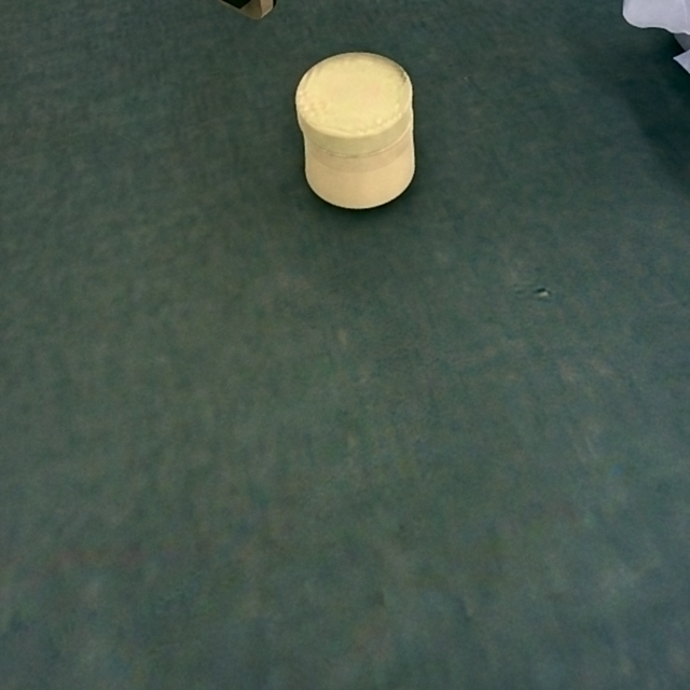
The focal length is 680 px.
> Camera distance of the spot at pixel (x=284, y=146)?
351 mm.
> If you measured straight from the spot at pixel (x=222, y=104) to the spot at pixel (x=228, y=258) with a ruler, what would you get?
103 mm.
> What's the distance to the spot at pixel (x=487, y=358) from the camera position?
286 mm.
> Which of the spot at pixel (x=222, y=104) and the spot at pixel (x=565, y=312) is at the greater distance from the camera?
The spot at pixel (x=222, y=104).
